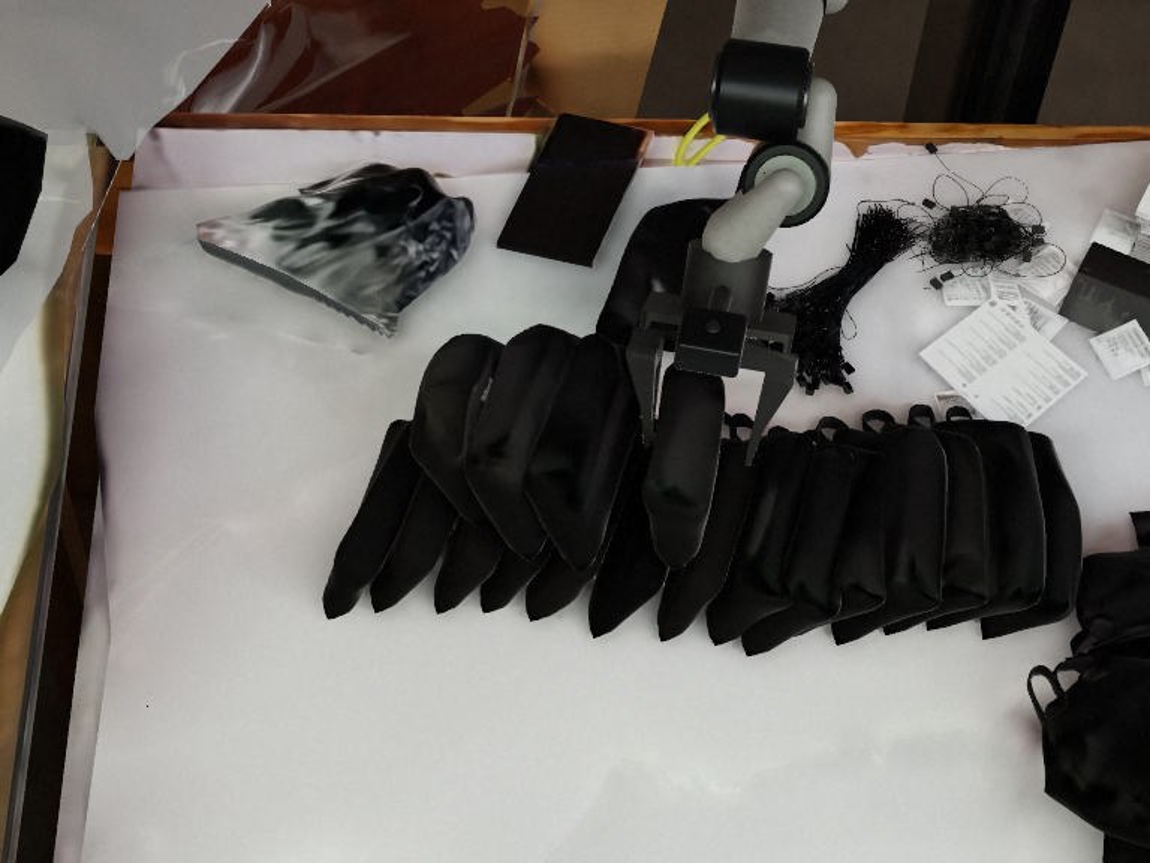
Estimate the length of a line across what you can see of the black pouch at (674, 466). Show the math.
Physical size ≈ 4.6 cm
Endpoints: (650, 462), (717, 474)
Size in pixels = √((717 - 650)² + (474 - 462)²) = 68 px
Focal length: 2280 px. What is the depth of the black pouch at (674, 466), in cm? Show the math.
Depth = focal length × physical size / size in pixels = 2280 × 4.6 / 68 = 154.2 cm
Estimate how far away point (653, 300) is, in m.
1.550
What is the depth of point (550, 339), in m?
1.592
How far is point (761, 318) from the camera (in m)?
1.535
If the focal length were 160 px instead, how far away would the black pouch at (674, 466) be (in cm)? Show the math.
Depth = focal length × physical size / size in pixels = 160 × 4.6 / 68 = 10.8 cm
